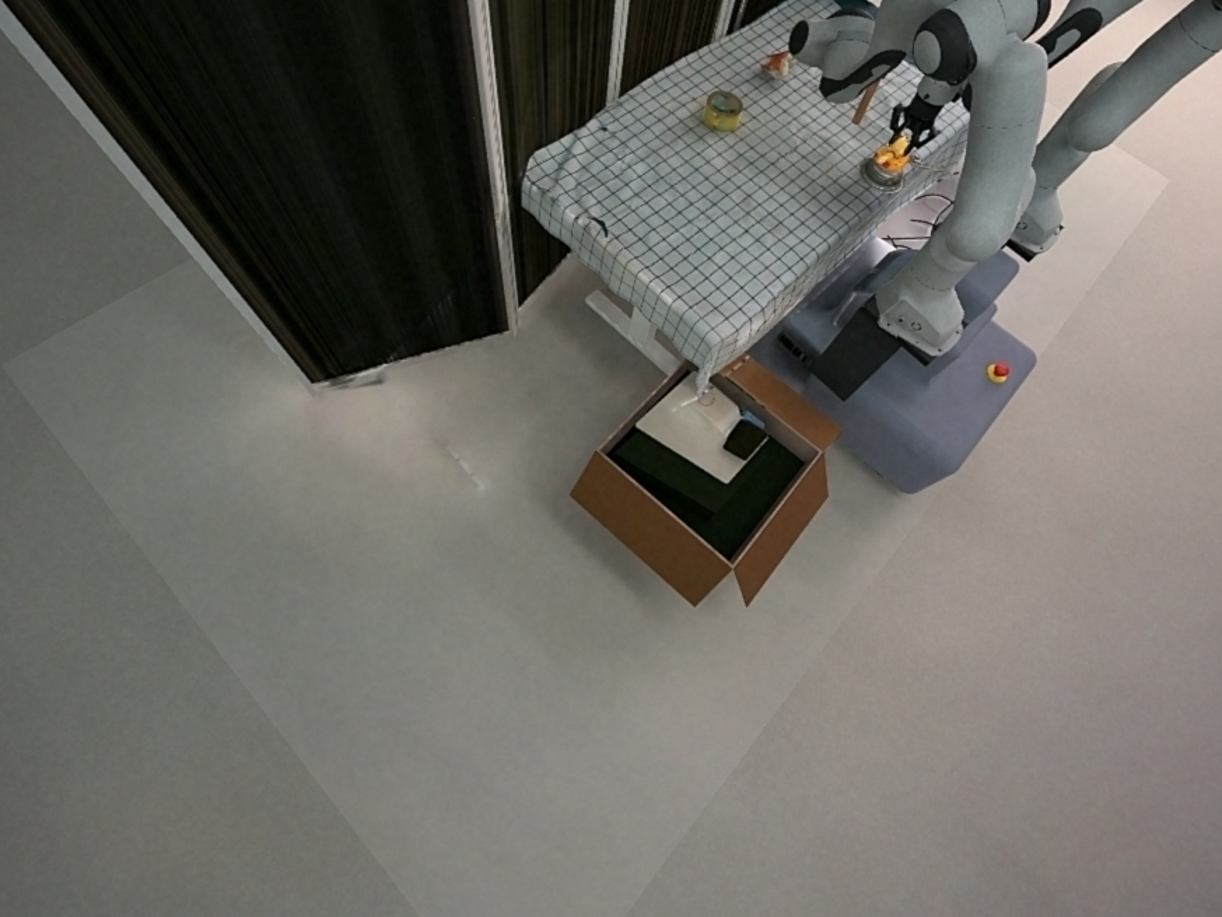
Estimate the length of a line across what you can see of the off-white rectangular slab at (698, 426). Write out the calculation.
Actual size ≈ 26.6 cm
Edges: (664, 396), (742, 466)
Apparent size = √((742 - 664)² + (466 - 396)²) = 105 px
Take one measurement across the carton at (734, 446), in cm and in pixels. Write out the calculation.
Actual size ≈ 62.2 cm
Edges: (645, 562), (784, 383)
Apparent size = √((784 - 645)² + (562 - 383)²) = 227 px
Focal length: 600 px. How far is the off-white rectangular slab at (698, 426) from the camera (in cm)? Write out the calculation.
Distance = focal length × actual size / apparent size = 600 × 26.6 / 105 = 152.0 cm
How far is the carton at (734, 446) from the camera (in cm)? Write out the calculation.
Distance = focal length × actual size / apparent size = 600 × 62.2 / 227 = 164.4 cm
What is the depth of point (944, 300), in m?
1.362
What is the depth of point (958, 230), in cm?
112.7
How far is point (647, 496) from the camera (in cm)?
144.9
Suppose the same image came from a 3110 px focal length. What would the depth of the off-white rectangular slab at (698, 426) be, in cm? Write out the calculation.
Distance = focal length × actual size / apparent size = 3110 × 26.6 / 105 = 787.9 cm
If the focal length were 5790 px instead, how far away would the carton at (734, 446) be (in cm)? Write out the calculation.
Distance = focal length × actual size / apparent size = 5790 × 62.2 / 227 = 1586.5 cm
